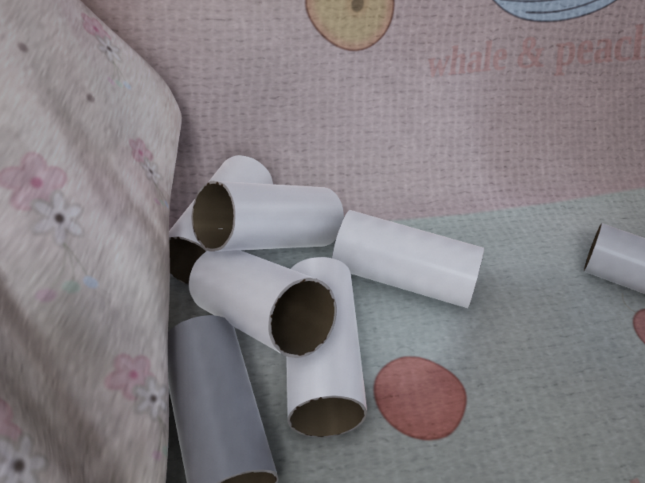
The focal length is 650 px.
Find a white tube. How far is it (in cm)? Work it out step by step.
Pixel: (226, 278)
Edges: (249, 334), (275, 263)
Size in the image = sqrt((275 - 249)**2 + (334 - 263)**2) = 76 px
Physical size ~ 4.2 cm
Depth = focal length * physical size / size in the image = 650 * 4.2 / 76 = 35.9 cm
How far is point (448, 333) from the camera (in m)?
0.433
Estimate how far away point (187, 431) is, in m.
0.322
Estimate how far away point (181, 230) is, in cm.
41.6
